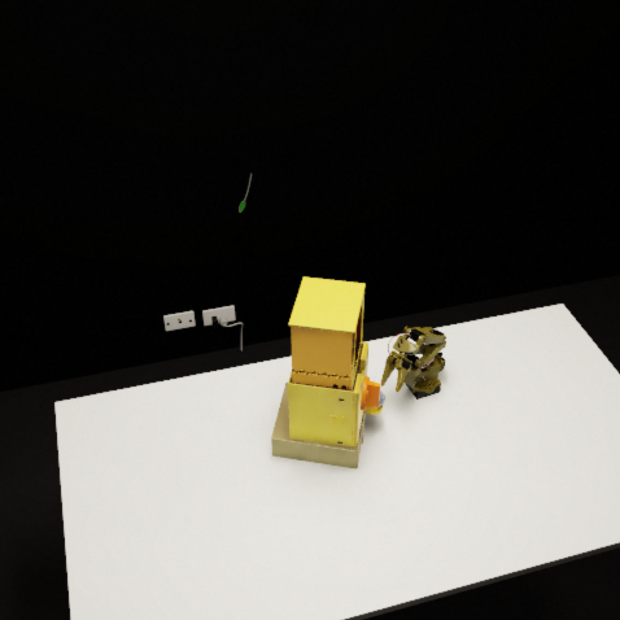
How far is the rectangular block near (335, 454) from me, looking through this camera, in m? around 2.22 m
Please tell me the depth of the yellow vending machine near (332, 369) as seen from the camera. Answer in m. around 2.05 m
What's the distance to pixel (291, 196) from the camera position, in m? around 3.33 m
